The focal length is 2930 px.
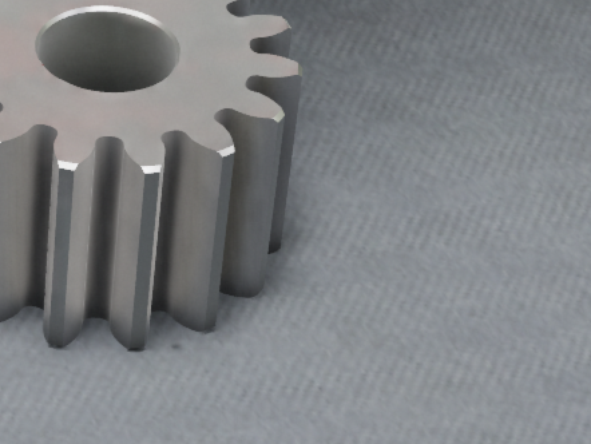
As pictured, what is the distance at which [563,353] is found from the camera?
325mm

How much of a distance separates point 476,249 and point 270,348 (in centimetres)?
3.1

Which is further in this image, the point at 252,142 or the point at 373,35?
the point at 373,35

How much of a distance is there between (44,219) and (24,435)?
0.024 meters

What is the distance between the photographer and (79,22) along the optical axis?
32.4 centimetres

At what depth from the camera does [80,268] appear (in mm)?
313

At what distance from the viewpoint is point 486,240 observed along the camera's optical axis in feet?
1.114

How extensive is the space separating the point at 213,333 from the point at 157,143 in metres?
0.027

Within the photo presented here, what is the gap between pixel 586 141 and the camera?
0.356 meters

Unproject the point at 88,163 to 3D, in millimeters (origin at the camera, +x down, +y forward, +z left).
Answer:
(-6, 304, 21)

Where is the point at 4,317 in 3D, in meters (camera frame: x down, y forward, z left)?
(0.010, 0.320, 0.032)

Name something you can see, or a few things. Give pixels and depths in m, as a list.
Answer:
- metal gear (95, 102): 0.310 m

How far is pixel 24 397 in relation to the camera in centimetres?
31.1

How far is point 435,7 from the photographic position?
14.76 inches

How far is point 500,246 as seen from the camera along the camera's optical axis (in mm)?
339

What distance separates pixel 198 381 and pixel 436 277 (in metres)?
0.034

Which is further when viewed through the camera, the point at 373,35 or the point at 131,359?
the point at 373,35

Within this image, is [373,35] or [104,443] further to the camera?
[373,35]
